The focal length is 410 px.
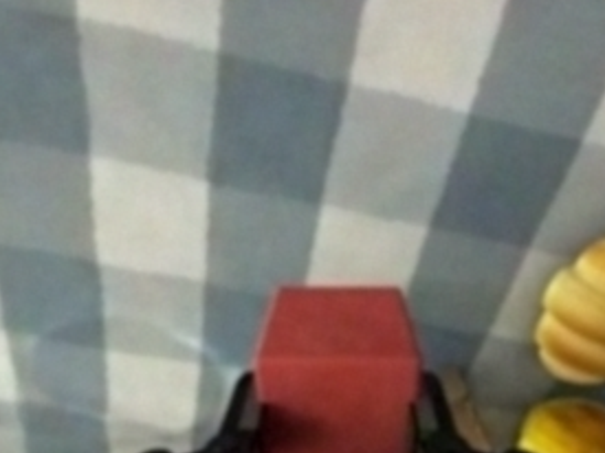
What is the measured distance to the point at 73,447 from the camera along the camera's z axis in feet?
0.882

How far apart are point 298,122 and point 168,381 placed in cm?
16.9

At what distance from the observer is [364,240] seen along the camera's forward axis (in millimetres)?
204

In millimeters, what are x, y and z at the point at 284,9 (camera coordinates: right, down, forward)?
(-4, -79, 178)

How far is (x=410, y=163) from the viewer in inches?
7.49

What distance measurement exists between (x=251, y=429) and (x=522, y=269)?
0.162 meters

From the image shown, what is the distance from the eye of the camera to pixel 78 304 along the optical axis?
0.757 ft

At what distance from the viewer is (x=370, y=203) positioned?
7.79 inches

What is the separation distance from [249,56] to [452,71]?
83 mm

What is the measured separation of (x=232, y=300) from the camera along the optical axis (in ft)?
0.727

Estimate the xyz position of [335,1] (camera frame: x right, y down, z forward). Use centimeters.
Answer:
(1.6, -8.2, 17.5)

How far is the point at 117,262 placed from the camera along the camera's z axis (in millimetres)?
220

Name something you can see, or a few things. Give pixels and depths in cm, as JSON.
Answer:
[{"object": "red block", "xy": [353, 348], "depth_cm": 11.7}]

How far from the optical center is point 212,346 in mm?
233
